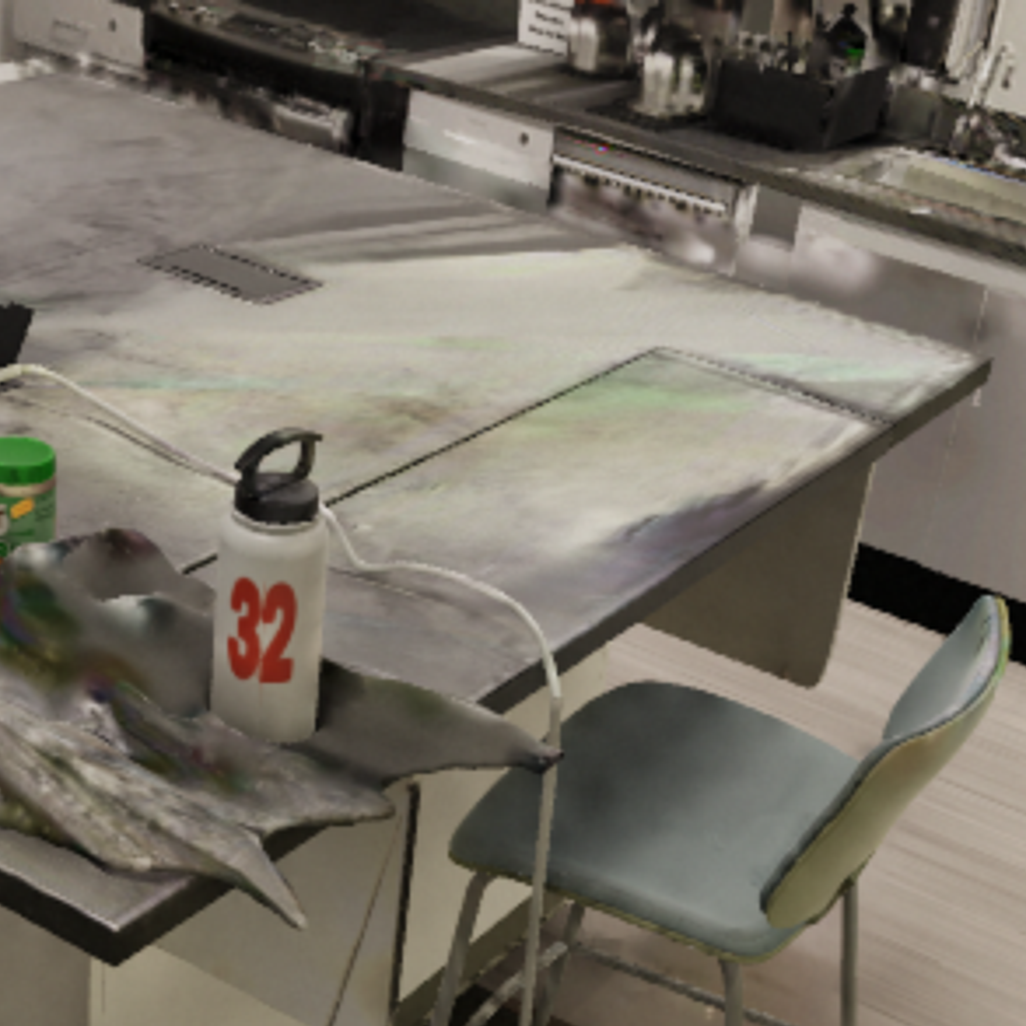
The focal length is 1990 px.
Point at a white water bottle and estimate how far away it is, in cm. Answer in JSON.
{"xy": [250, 691], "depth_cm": 167.5}
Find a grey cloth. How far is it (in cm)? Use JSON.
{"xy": [64, 737], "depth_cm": 161.4}
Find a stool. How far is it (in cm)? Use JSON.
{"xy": [782, 821], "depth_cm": 236.6}
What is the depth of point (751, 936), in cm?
215.3
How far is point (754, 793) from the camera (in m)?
2.40
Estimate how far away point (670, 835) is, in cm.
229.0
